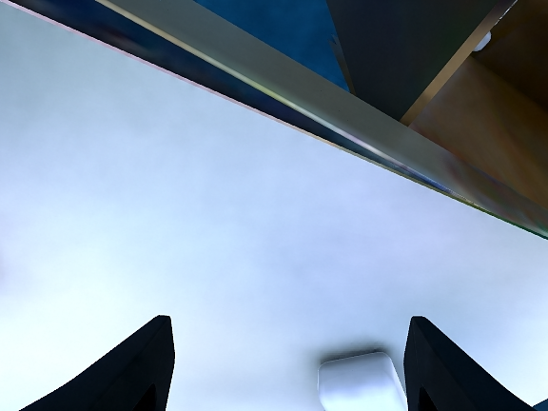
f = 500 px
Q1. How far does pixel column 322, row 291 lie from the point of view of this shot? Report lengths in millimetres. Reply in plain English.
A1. Looks like 236 mm.

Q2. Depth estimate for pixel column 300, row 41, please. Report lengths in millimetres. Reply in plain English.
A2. Roughly 888 mm from the viewpoint.

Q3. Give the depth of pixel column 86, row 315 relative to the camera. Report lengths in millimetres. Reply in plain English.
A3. 254 mm from the camera.

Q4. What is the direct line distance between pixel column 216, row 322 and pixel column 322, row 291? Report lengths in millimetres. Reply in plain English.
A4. Somewhere around 59 mm.

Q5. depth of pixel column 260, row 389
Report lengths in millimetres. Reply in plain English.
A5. About 303 mm.

